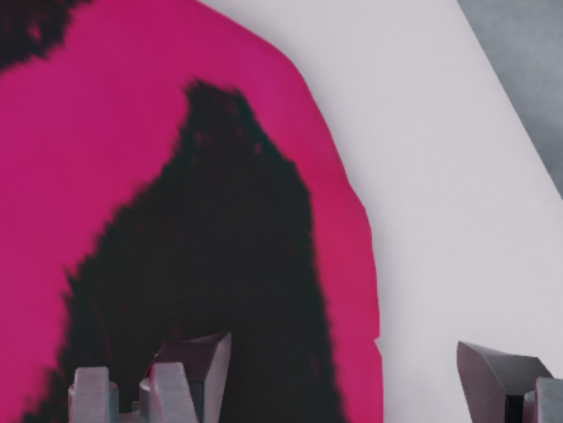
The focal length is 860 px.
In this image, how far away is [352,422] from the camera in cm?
25.3

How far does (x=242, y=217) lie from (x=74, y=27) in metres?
0.093

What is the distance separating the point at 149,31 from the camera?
0.974ft

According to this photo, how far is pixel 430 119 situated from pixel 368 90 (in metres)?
0.024

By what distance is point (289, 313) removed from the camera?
0.871ft

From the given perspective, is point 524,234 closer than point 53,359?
No

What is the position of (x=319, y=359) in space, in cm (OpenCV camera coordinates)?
(1.1, 4.4, 26.0)

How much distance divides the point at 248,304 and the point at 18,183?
8.7 cm

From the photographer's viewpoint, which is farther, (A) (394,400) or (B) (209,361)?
(A) (394,400)

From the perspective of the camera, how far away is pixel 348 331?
0.858 feet

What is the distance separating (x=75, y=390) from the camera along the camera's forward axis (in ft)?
0.457

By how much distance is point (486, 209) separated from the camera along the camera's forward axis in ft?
0.934

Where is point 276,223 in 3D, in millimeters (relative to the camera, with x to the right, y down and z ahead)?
(-2, 4, 273)

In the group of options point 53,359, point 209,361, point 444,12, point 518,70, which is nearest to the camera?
point 209,361

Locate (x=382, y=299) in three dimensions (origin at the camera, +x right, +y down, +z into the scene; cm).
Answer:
(3.2, 2.8, 27.4)

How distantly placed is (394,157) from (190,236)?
0.245 ft

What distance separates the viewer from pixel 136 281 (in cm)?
26.7

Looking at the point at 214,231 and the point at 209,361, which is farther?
the point at 214,231

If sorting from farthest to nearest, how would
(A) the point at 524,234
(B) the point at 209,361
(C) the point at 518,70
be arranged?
(C) the point at 518,70, (A) the point at 524,234, (B) the point at 209,361

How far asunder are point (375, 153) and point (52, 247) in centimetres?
11.1

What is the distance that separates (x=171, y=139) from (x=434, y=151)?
89 mm

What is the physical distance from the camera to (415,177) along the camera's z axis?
290 millimetres

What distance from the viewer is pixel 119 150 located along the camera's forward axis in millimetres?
282
